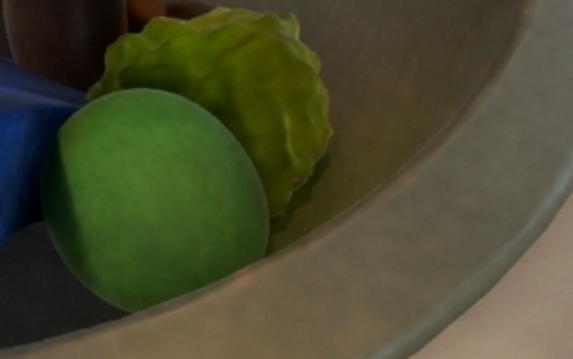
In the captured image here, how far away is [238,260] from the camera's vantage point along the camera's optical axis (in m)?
0.070

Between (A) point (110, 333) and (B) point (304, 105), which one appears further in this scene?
(B) point (304, 105)

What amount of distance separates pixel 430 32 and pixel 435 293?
0.217ft

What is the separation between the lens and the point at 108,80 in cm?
8.7

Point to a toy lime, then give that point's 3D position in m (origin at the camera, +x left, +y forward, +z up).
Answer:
(137, 183), at (0.018, 0.061, -0.001)

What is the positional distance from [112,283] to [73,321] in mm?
26

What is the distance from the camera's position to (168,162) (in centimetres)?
6.3

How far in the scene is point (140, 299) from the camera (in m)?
0.067

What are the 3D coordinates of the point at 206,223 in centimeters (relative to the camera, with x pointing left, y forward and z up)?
(1.0, 6.5, -0.5)

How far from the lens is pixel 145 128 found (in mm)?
64

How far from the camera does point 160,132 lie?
0.064 metres

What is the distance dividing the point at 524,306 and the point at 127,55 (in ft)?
0.225

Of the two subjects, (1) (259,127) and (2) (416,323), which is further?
(1) (259,127)

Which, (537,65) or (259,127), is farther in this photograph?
(259,127)

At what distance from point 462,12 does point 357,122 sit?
0.089 feet

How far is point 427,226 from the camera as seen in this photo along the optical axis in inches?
1.78

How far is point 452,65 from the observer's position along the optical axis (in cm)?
8.5

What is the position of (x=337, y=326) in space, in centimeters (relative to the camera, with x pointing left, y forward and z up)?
(-0.4, 4.0, -1.1)
